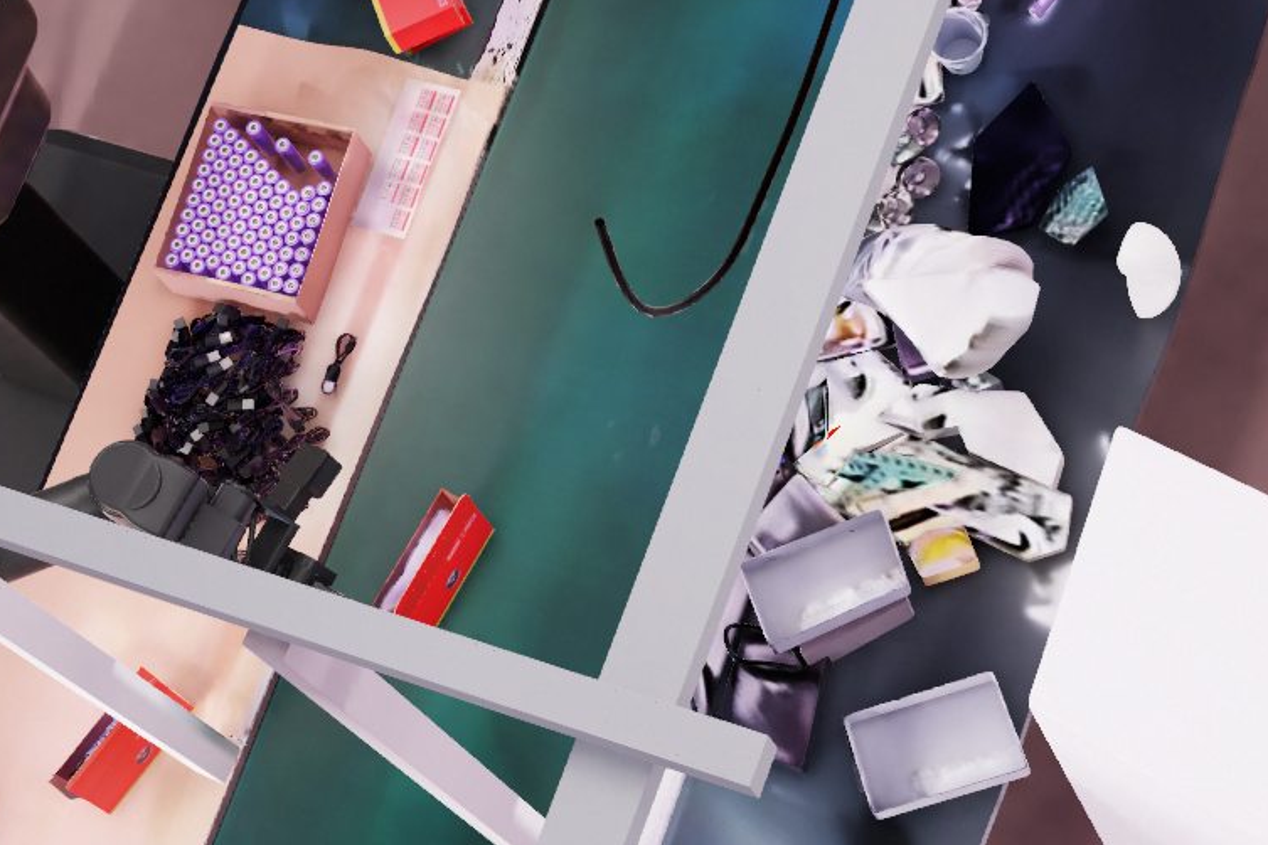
**Edge to edge, how wide is the grey rectangular container located at (906, 771)? [cm] Round it. Answer in JSON.**
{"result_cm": 11}

**Using depth, how far is the white sticker sheet located at (426, 106) from the grey rectangular container located at (906, 771)? [cm] Round it. Answer in JSON.**
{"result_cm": 96}

**Would you mind estimating how wide the grey tray located at (832, 576) is? [cm] Round it. Answer in JSON.**
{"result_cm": 10}

**How long is the grey tray located at (832, 576) in reality? [cm] Round it. Answer in JSON.**
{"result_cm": 16}

**What would the grey rectangular container located at (906, 771) measure tip to tip? [cm] Round it. Answer in JSON.**
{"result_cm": 16}

